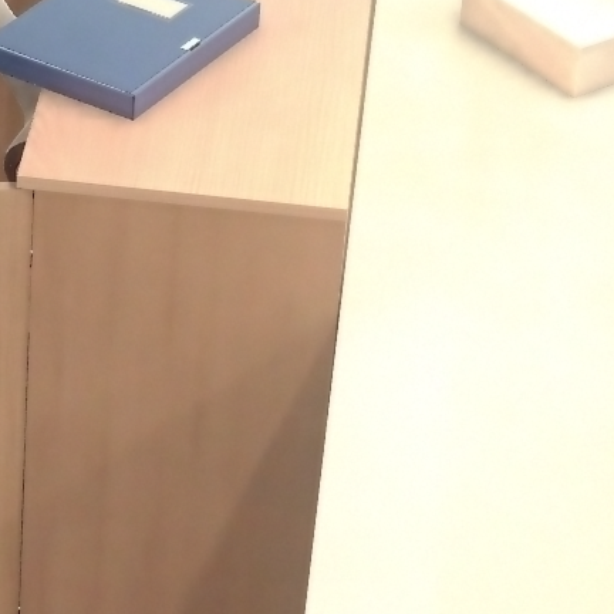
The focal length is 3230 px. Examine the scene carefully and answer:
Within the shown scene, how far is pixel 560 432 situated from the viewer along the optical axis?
12.775 feet

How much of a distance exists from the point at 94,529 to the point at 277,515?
0.812 ft

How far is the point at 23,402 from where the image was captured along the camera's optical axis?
13.787 feet

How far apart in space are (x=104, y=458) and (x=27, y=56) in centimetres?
53.4

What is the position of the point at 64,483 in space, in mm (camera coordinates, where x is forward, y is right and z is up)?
(4263, -320, -234)

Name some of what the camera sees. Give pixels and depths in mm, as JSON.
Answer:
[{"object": "blue file box", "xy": [174, 24], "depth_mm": 4284}, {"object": "white flat box", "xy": [599, 53], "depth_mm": 4574}]

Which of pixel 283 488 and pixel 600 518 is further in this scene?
pixel 283 488

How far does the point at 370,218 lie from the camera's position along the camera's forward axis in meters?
4.274

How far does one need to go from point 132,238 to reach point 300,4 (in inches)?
21.82

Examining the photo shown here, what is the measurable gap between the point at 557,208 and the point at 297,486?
51.6 centimetres

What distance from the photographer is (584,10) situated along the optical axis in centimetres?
463.9

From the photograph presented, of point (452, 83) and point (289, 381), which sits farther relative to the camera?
point (452, 83)

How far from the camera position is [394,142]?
14.583ft

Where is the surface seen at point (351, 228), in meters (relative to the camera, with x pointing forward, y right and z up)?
(4.250, 0.059, 0.104)

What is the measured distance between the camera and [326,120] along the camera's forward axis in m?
4.183

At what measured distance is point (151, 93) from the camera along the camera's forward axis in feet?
13.644

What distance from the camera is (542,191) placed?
436.7cm

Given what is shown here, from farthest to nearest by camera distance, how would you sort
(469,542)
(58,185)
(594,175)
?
(594,175) > (58,185) > (469,542)
